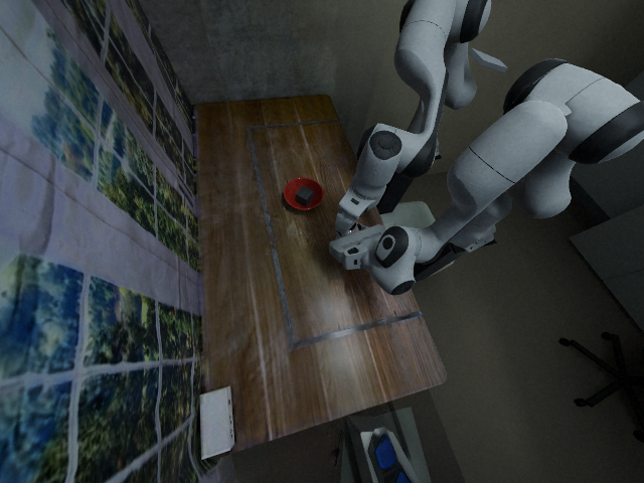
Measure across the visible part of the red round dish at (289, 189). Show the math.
True size: about 16.5 cm
Edges: (283, 193), (323, 193)
Size in pixels = 323 - 283 = 40 px
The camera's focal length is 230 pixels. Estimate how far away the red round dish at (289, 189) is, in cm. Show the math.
Depth = focal length * true size / size in pixels = 230 * 16.5 / 40 = 94.9 cm
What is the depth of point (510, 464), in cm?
135.0
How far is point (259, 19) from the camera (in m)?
1.000
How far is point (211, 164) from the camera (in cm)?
104.7
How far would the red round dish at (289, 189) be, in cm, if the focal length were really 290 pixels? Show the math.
Depth = focal length * true size / size in pixels = 290 * 16.5 / 40 = 119.6 cm
